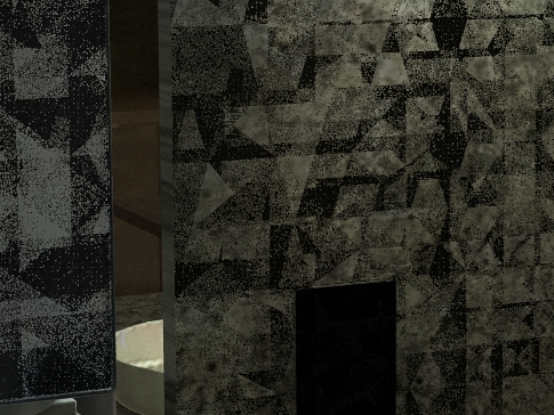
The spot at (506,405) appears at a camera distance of 132 cm.
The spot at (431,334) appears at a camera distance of 129 cm.
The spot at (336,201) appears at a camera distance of 123 cm.
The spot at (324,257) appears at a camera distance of 123 cm.
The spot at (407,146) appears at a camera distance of 124 cm.
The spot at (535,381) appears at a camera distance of 130 cm.
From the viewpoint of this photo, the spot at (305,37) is 123 cm away.
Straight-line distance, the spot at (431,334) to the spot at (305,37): 22 cm.
